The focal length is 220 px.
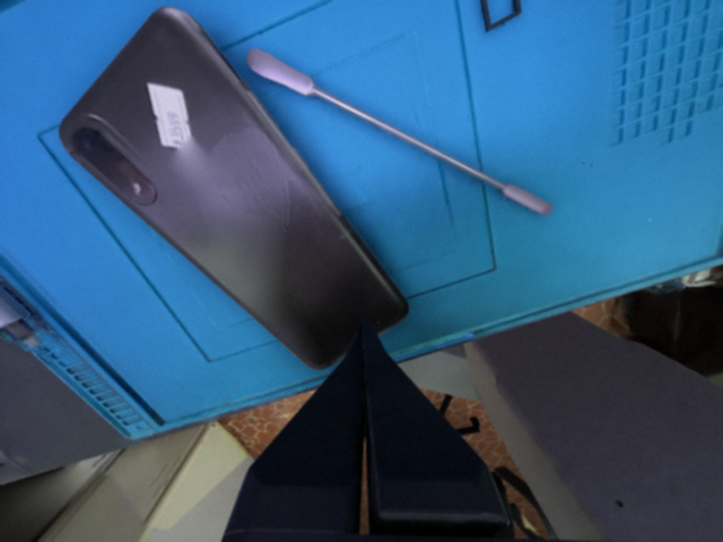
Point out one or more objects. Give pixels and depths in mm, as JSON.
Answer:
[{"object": "black back cover", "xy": [165, 164], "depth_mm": 91}]

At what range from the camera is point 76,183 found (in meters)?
0.11

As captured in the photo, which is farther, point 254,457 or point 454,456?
point 254,457

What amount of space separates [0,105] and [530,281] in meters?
0.27

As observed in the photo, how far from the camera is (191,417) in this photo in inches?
6.26

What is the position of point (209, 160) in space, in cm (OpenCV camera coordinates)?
(-6.4, -4.6, 9.2)

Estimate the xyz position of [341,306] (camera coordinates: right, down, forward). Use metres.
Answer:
(-0.011, 0.020, 0.122)

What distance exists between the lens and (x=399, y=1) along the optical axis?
8.8cm

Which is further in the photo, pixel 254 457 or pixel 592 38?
pixel 254 457

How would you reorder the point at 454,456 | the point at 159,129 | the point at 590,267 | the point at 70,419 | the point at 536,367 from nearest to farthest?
the point at 454,456 → the point at 159,129 → the point at 590,267 → the point at 70,419 → the point at 536,367

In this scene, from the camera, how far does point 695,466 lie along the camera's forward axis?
173 mm

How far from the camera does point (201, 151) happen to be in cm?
9.0

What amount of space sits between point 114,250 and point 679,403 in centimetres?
46.7

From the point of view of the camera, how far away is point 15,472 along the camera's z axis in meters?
0.18

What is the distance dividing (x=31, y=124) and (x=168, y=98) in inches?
2.99

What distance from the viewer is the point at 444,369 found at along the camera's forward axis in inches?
25.29

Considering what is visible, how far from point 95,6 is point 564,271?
25.3cm

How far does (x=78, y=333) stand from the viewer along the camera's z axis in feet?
0.45
